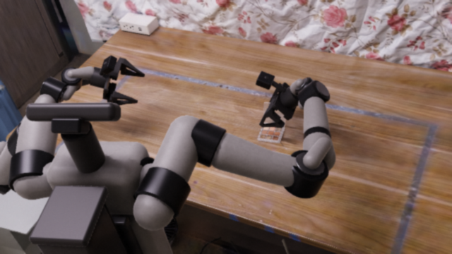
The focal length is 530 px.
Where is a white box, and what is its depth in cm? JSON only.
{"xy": [128, 25], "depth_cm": 208.4}
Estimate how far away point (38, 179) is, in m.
1.090
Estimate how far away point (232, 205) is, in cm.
139.8
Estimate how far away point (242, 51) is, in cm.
190.6
